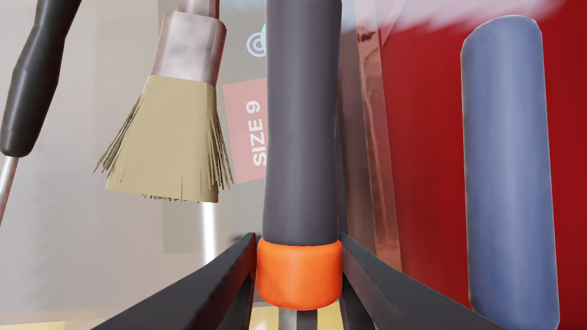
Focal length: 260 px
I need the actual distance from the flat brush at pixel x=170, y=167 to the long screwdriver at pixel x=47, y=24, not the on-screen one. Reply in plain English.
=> The flat brush at pixel x=170, y=167 and the long screwdriver at pixel x=47, y=24 are 7.4 cm apart.
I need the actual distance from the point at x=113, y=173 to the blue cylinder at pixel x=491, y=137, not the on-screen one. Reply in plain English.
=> The point at x=113, y=173 and the blue cylinder at pixel x=491, y=137 are 13.2 cm apart.
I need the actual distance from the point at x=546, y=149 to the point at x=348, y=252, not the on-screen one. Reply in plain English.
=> The point at x=546, y=149 and the point at x=348, y=252 are 7.3 cm apart.
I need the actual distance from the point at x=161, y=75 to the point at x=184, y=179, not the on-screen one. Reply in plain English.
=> The point at x=161, y=75 and the point at x=184, y=179 are 4.0 cm apart.
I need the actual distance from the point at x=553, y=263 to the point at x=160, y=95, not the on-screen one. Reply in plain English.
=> The point at x=553, y=263 and the point at x=160, y=95 are 14.3 cm apart.
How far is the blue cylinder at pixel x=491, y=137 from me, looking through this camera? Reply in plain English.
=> The depth of the blue cylinder at pixel x=491, y=137 is 8.8 cm.
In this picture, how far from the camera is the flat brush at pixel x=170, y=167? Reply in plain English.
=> The depth of the flat brush at pixel x=170, y=167 is 9.4 cm.
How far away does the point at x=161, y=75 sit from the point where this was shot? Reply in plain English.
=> Looking through the camera, the point at x=161, y=75 is about 9.7 cm away.
